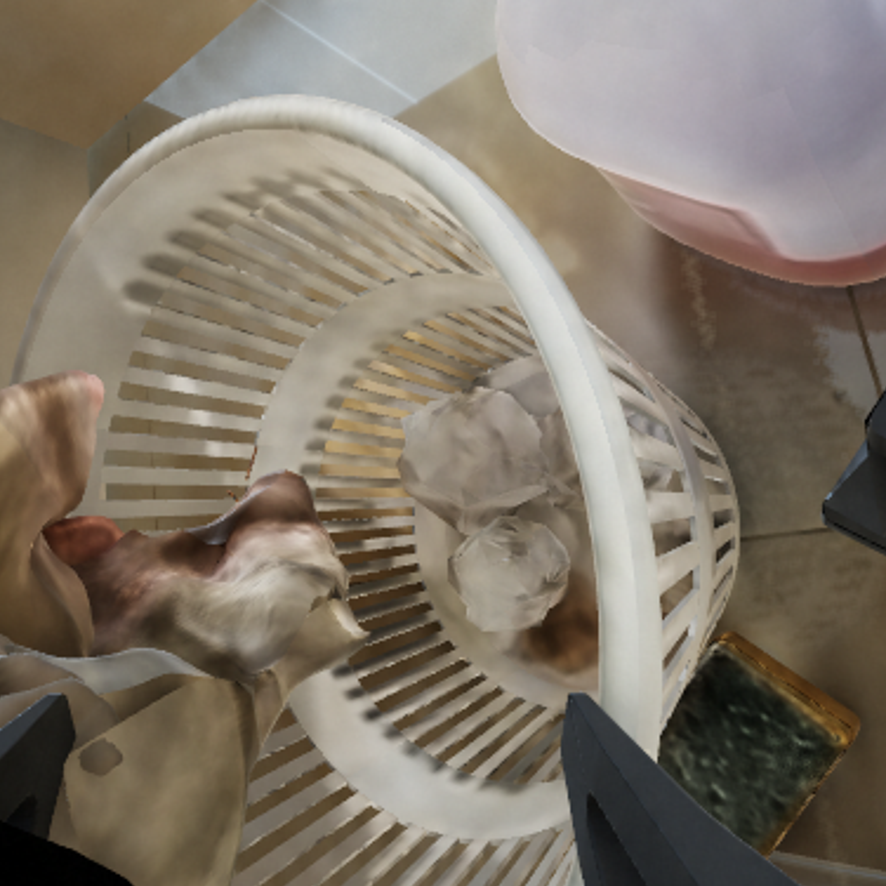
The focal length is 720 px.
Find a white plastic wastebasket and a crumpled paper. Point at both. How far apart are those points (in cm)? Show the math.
White plastic wastebasket: at (128, 269), depth ~ 29.5 cm
Crumpled paper: at (536, 564), depth ~ 39.2 cm
Gap across the image ~ 23.7 cm
Depth gap = 39.2 - 29.5 = 9.7 cm
Total distance = sqrt(gap across the image**2 + depth gap**2) = sqrt(23.7**2 + 9.7**2) = 25.6 cm
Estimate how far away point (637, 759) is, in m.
0.10
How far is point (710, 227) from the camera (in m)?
0.32
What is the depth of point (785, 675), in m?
0.35
